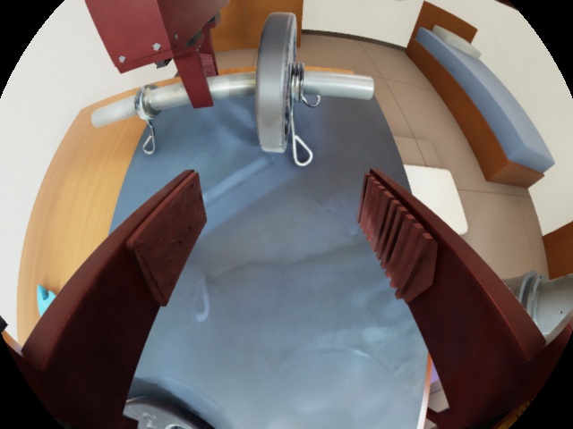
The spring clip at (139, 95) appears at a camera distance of 17 cm.
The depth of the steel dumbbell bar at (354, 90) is 18 cm.
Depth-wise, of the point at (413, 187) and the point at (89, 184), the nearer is the point at (89, 184).
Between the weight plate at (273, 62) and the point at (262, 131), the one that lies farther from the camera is the point at (262, 131).
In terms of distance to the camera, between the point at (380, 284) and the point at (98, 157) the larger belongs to the point at (98, 157).
